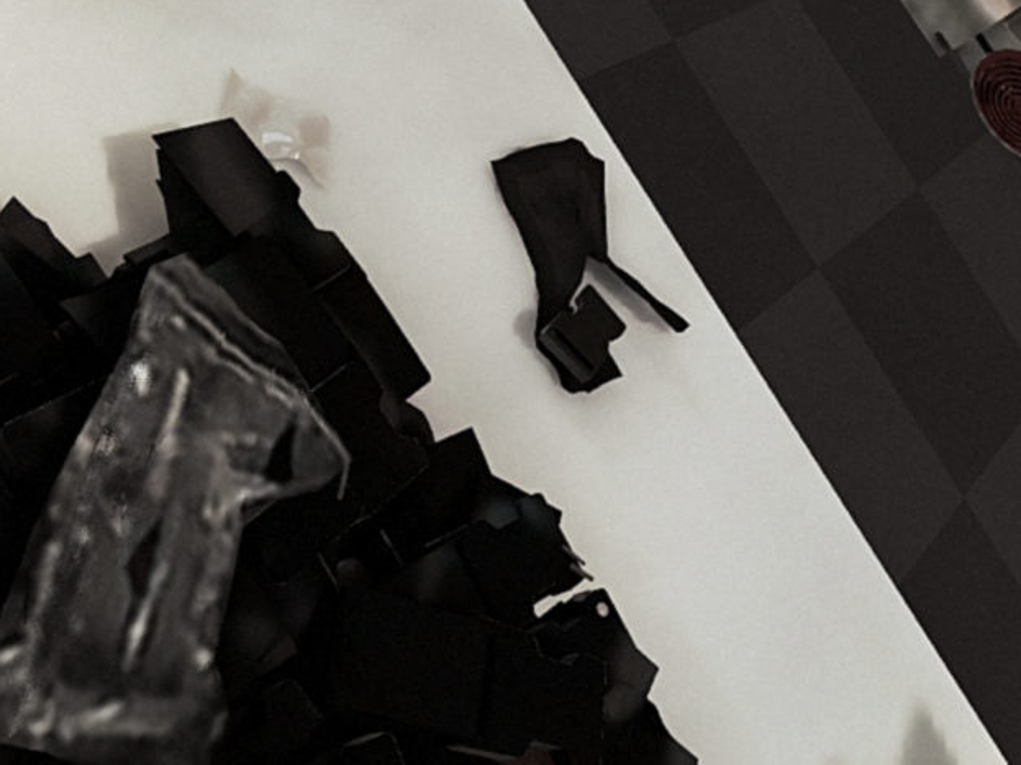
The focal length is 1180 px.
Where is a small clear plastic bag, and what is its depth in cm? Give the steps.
Location: (312, 128)
Opposite edges: (223, 100), (327, 150)
Size in the image = √((327 − 223)² + (150 − 100)²) = 115 px
Real size ≈ 5.7 cm
Distance = focal length × real size / size in the image = 1180 × 5.7 / 115 = 58.5 cm
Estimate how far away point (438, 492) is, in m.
0.48
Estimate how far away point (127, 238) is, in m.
0.50
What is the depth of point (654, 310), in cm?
66.5
